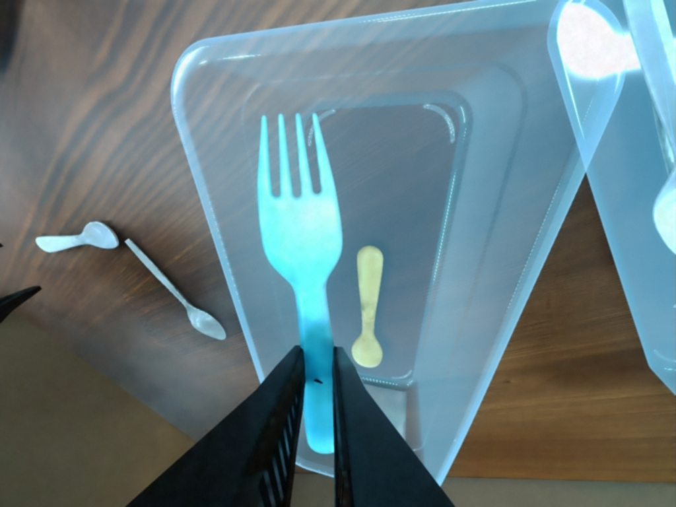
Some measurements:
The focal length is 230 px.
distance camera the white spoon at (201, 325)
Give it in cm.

about 30.0 cm

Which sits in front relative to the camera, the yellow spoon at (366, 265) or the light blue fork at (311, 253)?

the light blue fork

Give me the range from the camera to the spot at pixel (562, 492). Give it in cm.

about 30.1 cm

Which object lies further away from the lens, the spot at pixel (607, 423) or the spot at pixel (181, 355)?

the spot at pixel (181, 355)

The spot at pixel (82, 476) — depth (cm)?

about 42.8 cm

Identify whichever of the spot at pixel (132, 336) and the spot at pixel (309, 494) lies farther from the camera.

the spot at pixel (309, 494)

